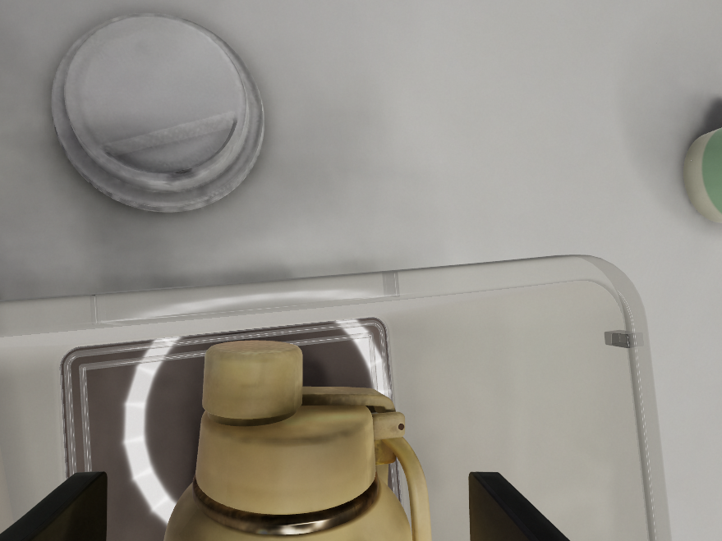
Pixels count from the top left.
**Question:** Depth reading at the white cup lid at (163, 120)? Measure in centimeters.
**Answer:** about 16.3 centimetres

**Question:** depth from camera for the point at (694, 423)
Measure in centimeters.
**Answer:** about 29.0 centimetres

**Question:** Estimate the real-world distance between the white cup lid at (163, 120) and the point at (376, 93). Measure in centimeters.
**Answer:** about 11.2 centimetres

